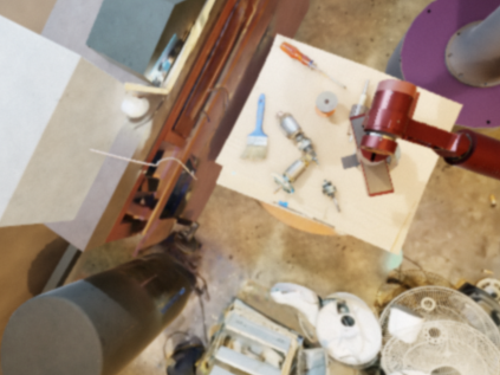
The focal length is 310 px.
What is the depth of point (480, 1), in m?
1.184
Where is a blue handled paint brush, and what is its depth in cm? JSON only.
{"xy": [259, 144], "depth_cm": 95.7}
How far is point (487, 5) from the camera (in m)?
1.178
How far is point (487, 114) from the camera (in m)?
1.152
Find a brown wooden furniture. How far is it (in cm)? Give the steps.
Location: (228, 40)
Endpoints: (185, 135), (252, 4)
Apparent size = √((252 - 185)² + (135 - 4)²) = 147 px
Physical size ≈ 48.6 cm
Depth = focal length × physical size / apparent size = 310 × 48.6 / 147 = 102.5 cm
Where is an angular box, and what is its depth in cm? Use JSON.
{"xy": [138, 1], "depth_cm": 69.7}
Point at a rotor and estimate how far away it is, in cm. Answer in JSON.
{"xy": [297, 167], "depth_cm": 90.1}
